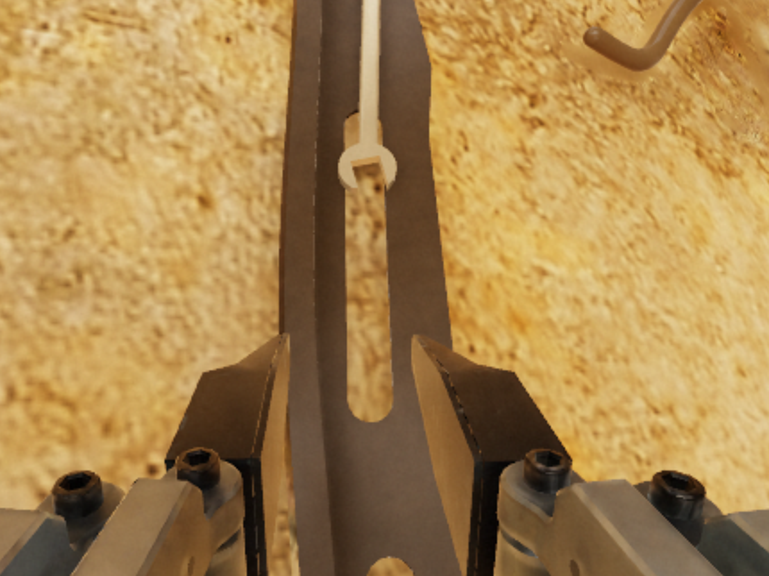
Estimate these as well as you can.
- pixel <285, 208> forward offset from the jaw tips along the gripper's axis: 9.2 centimetres
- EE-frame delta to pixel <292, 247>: 1.7 centimetres to the left, 0.2 centimetres up and 8.1 centimetres forward
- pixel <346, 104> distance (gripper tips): 15.4 centimetres
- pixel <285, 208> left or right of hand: left
